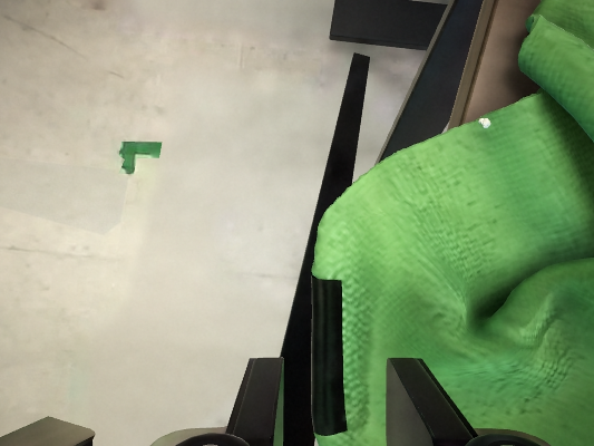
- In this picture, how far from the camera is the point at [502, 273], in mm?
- 150mm
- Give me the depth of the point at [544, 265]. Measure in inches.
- 5.8in
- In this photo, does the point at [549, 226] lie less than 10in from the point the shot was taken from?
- yes
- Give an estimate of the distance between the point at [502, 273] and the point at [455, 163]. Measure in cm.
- 3.8cm
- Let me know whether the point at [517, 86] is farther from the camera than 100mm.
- yes
